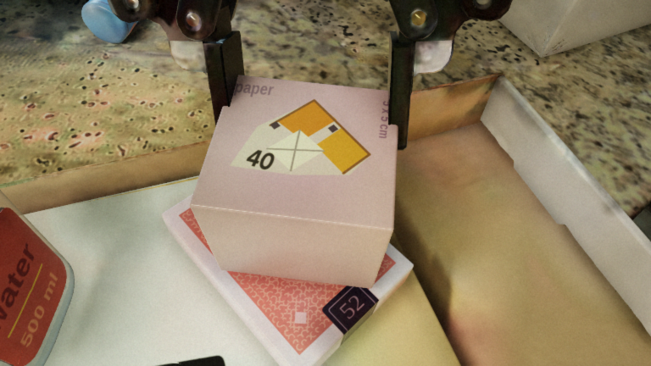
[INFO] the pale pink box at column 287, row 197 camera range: 0.131 m.
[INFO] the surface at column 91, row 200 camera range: 0.211 m.
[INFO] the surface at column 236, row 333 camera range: 0.180 m.
